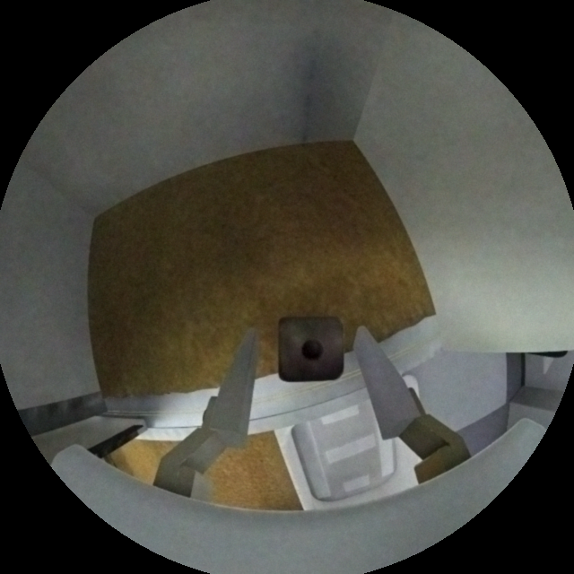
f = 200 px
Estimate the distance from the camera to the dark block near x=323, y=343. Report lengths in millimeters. The image puts the dark block near x=323, y=343 at a depth of 103 mm.
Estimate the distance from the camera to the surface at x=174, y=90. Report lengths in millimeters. The image puts the surface at x=174, y=90 at a depth of 123 mm.
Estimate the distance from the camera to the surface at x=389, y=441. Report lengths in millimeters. The image puts the surface at x=389, y=441 at a depth of 376 mm.
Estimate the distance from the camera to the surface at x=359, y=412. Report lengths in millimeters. The image puts the surface at x=359, y=412 at a depth of 397 mm.
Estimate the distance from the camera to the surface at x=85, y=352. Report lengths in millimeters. The image puts the surface at x=85, y=352 at a depth of 179 mm.
